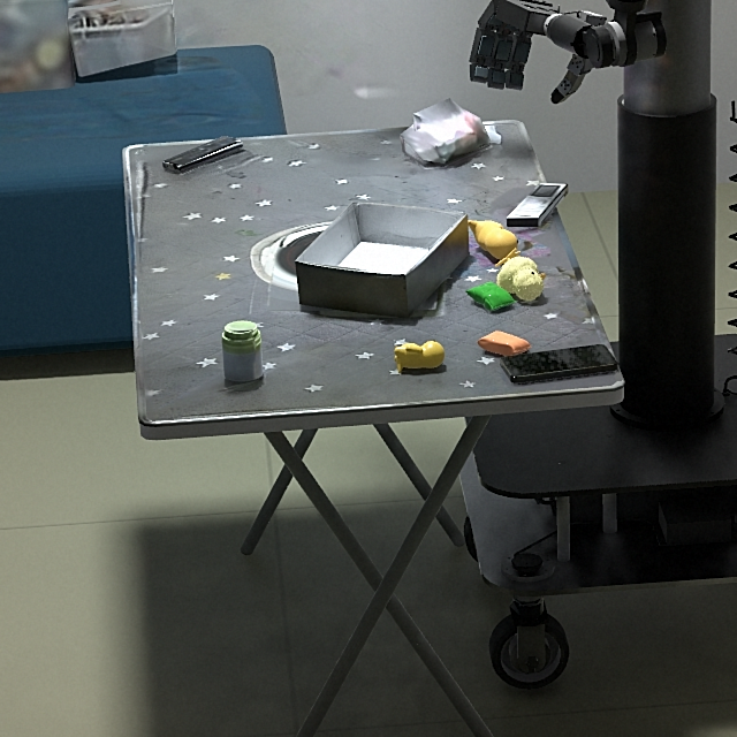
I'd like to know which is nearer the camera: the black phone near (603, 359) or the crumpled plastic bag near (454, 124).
black phone
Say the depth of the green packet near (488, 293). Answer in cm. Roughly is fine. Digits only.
430
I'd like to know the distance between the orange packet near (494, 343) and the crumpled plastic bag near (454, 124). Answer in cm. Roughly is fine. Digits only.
82
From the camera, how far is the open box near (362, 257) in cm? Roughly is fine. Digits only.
451
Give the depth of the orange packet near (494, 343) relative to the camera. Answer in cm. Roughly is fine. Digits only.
414
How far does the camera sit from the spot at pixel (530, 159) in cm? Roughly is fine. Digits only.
489
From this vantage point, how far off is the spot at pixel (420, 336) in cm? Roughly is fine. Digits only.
422
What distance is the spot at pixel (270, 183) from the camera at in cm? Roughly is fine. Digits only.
484
